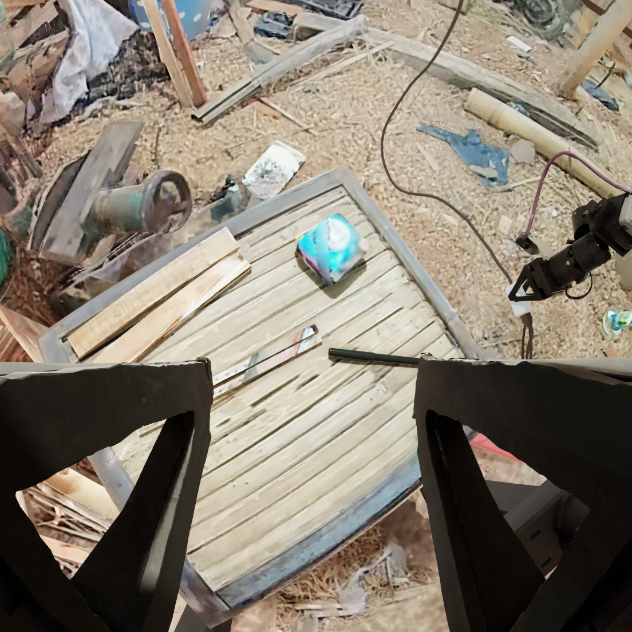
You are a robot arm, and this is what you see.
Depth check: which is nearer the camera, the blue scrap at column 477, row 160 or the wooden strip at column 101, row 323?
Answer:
the wooden strip
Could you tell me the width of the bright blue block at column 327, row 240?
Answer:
2.5 inches
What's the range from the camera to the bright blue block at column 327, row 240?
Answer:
14.7 inches
